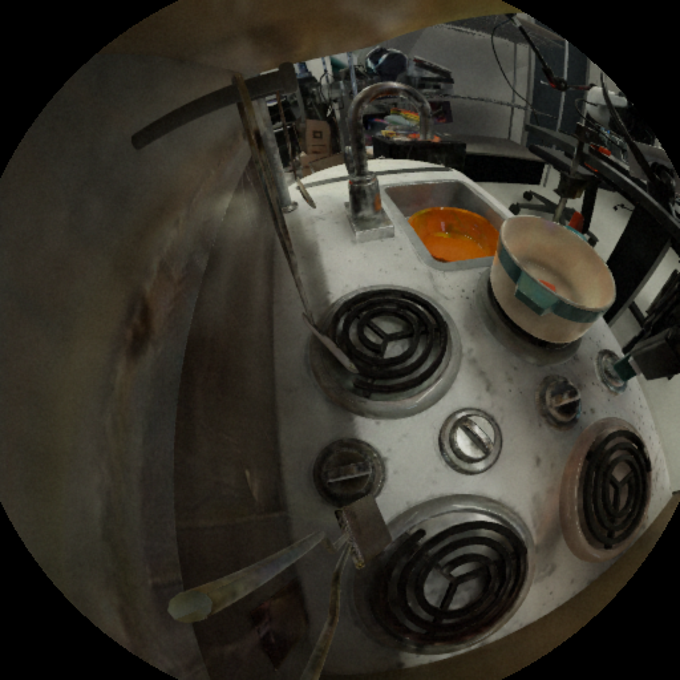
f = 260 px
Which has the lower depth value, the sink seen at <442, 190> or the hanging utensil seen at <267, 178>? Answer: the hanging utensil
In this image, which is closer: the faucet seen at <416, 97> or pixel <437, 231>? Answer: the faucet seen at <416, 97>
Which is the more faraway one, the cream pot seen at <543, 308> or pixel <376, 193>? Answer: pixel <376, 193>
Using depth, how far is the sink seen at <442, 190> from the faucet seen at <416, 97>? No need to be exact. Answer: 0.25m
